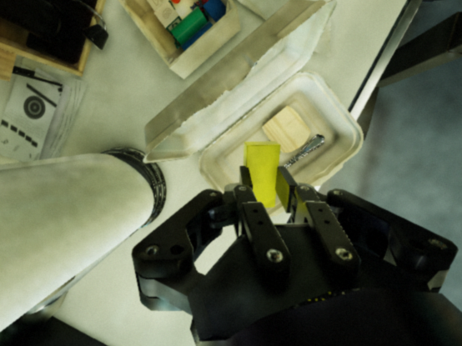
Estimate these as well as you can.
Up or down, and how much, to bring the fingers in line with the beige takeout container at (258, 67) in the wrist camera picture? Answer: Up: 0.094 meters
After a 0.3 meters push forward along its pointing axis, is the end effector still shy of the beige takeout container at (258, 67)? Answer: No
